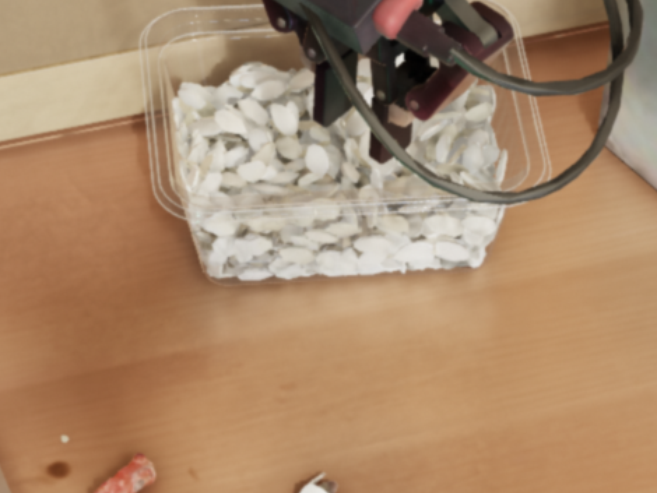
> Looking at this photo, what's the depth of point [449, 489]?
4.1 feet
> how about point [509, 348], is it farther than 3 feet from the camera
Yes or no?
Yes
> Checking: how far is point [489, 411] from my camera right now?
4.2 feet
